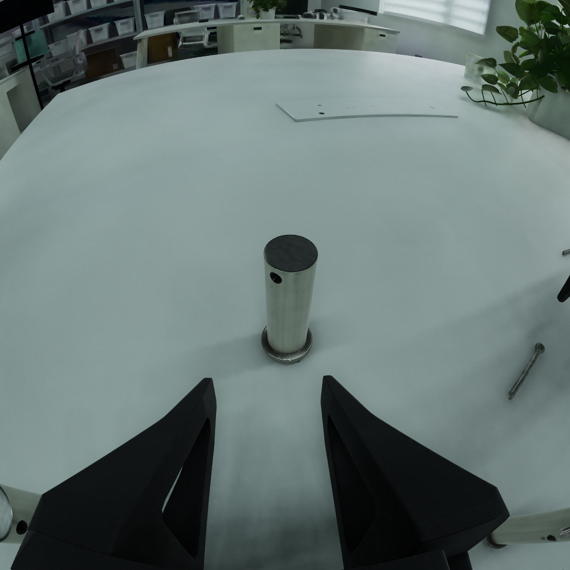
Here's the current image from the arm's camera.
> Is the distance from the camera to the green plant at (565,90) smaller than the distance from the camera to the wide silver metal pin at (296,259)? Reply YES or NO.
NO
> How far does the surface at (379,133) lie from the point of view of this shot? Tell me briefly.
The depth is 0.337 metres.
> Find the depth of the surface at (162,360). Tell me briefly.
Roughly 0.153 metres.
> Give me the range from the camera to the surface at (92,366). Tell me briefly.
Roughly 0.147 metres.
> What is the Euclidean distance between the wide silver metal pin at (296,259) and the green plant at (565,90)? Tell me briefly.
Roughly 0.783 metres.
